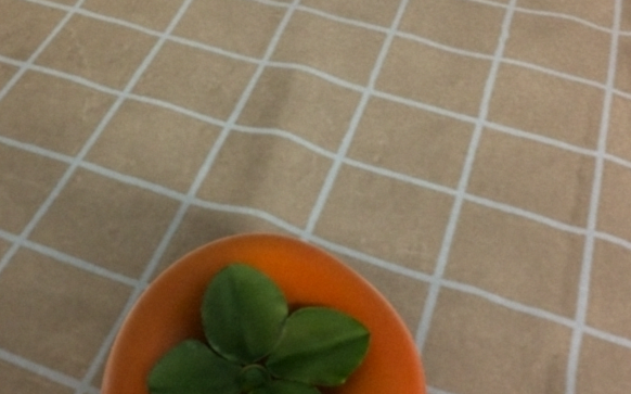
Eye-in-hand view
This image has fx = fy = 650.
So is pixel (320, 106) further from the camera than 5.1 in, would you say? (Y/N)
Y

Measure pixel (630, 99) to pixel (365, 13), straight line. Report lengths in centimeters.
12.0 cm

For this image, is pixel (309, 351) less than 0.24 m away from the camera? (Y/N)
Y

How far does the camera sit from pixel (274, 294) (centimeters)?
15.7 cm

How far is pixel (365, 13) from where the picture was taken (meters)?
0.307 m

